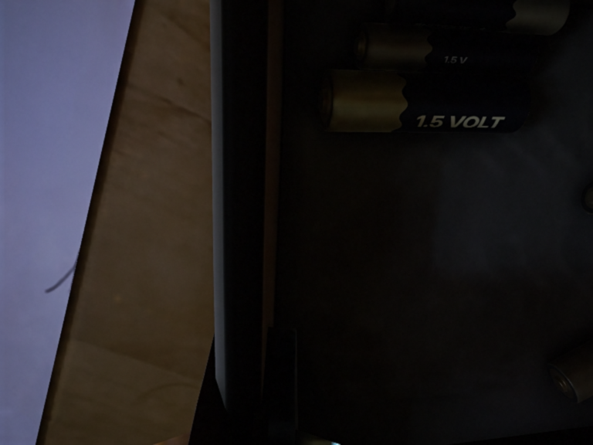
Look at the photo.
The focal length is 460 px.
Q1. distance from fingertips to the battery at (455, 50)?
A. 8.4 cm B. 3.9 cm
A1. A

